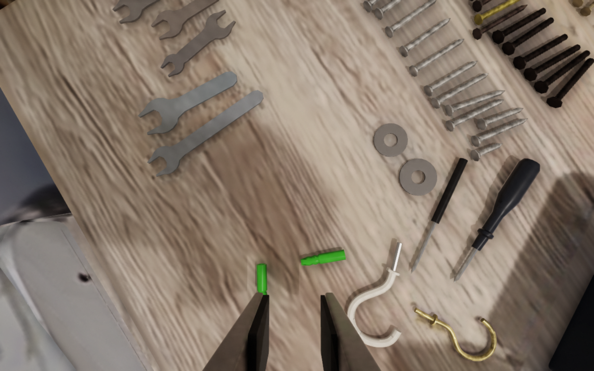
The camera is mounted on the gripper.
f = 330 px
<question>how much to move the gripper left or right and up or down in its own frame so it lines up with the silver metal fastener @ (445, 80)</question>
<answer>right 3.8 inches, up 5.4 inches</answer>
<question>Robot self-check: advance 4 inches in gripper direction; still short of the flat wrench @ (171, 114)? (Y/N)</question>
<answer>N</answer>
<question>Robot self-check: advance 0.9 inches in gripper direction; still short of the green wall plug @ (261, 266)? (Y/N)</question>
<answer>Y</answer>
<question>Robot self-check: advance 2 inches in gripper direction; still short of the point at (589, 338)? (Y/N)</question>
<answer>N</answer>
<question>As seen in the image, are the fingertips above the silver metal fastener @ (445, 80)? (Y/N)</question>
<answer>N</answer>
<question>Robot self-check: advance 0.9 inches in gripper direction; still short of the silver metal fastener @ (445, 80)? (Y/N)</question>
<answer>Y</answer>
